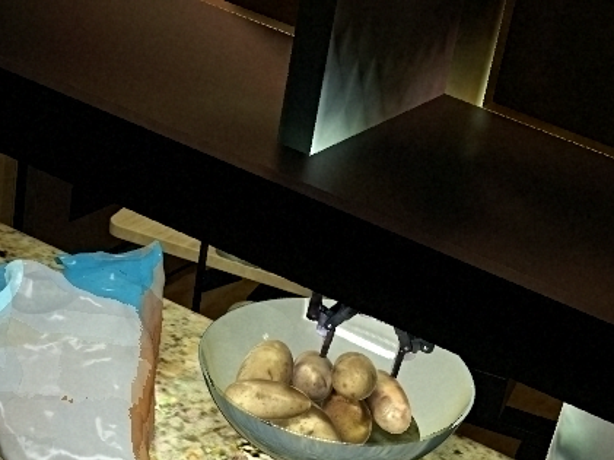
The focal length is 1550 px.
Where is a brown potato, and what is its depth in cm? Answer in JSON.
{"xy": [363, 380], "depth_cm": 163.7}
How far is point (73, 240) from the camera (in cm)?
338.2
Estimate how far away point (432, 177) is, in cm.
105.3
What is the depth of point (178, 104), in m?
1.073
